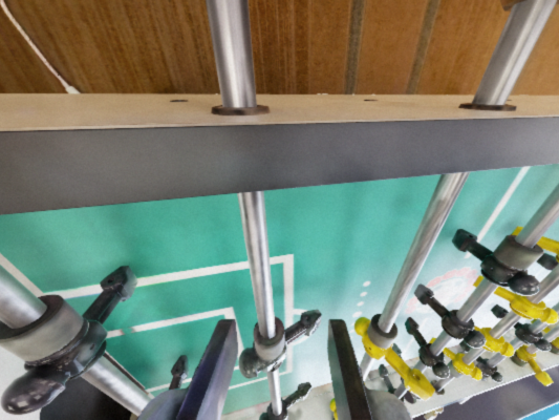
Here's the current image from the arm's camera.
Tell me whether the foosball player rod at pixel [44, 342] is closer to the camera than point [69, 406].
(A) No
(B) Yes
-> B
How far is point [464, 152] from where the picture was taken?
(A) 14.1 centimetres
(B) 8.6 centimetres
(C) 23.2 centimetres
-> B
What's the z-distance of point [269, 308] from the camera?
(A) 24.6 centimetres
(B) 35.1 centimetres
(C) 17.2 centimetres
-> C
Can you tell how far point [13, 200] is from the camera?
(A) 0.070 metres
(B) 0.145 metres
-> A
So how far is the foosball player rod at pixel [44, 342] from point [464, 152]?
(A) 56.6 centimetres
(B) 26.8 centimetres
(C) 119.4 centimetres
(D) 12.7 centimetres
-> B
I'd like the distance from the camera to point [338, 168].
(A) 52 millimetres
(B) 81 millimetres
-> B
